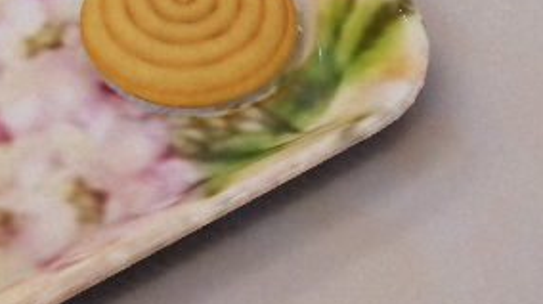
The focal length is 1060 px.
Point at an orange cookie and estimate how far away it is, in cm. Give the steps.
Pixel: (207, 12)
Edge pixels: (80, 23), (298, 23)
Apparent span = 298 − 80 = 218 px
True span ≈ 4.2 cm
Distance = focal length × true span / apparent span = 1060 × 4.2 / 218 = 20.4 cm
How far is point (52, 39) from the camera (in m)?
0.204
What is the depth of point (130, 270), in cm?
17.5
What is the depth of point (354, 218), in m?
0.184
